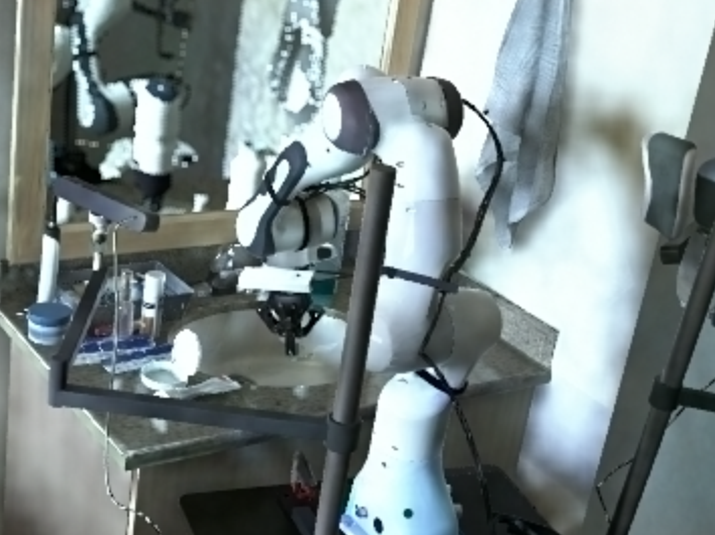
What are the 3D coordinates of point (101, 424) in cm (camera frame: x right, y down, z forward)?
(-40.0, 24.7, 201.5)

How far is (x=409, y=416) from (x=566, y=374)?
2.053 ft

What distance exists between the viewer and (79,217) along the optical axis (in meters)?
2.389

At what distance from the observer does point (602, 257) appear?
230.2cm

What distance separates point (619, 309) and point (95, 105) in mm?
1009

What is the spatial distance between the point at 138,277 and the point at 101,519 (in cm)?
49.8

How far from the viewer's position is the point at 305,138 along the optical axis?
205.3cm

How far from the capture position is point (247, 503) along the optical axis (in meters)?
2.061

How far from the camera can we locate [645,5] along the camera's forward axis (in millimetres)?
2171

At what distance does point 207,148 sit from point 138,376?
52.3 centimetres

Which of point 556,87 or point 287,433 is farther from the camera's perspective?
point 556,87

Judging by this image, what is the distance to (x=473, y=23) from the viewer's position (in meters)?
2.549

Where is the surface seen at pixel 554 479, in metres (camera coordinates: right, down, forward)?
(0.384, 0.413, 2.460)

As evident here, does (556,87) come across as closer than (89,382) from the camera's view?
No

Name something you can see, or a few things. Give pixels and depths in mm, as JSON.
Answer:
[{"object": "white oval case", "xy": [186, 342], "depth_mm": 2184}, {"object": "grey hanging towel", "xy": [532, 166], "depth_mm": 2349}]

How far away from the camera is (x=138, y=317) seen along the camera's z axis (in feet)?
7.689

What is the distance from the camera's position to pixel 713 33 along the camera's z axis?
2.057 metres
